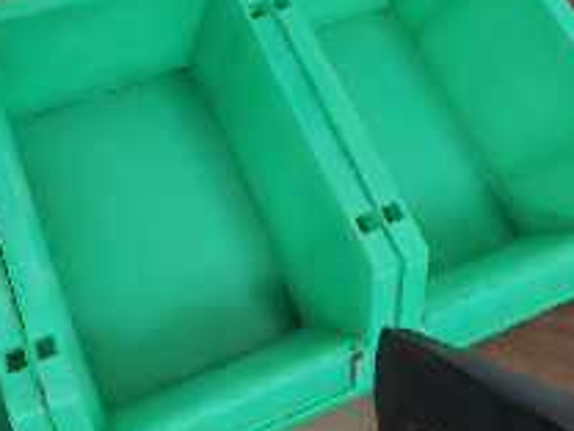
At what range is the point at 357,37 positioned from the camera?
0.320m

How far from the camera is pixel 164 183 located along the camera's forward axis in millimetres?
266

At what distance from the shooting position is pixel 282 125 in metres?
0.221

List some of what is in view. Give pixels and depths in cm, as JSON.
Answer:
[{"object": "green bin", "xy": [553, 139], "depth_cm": 28.2}]

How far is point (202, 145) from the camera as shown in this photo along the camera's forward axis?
27.8 centimetres

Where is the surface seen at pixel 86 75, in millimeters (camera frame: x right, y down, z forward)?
(-96, -66, 251)

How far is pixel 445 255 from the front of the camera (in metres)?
0.301

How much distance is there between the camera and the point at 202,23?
0.830 feet

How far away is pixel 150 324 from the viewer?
0.816 ft

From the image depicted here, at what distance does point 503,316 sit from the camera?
0.874 ft

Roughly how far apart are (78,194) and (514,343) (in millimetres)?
213

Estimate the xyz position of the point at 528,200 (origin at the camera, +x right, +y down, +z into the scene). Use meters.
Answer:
(0.105, -0.010, 0.306)
